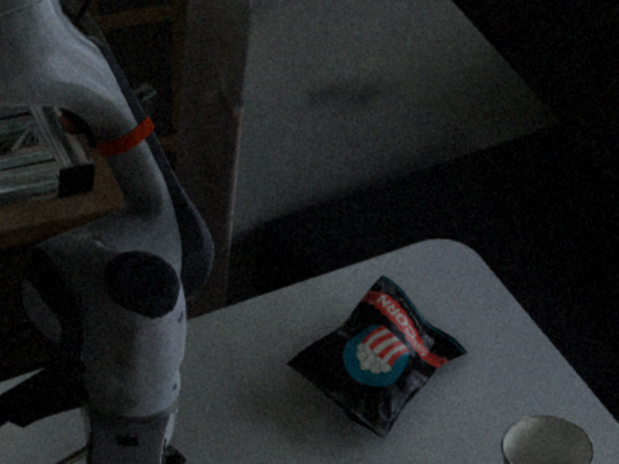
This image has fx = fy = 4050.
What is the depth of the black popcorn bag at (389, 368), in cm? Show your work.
True span ≈ 10.2 cm
Endpoints: (342, 324), (415, 393)
Span in pixels = √((415 − 342)² + (393 − 324)²) = 100 px
Distance from the camera = focal length × true span ÷ span in pixels = 4050 × 10.2 ÷ 100 = 413.1 cm
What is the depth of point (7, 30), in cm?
355.6
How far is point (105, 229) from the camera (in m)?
3.645
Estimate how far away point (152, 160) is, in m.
3.656
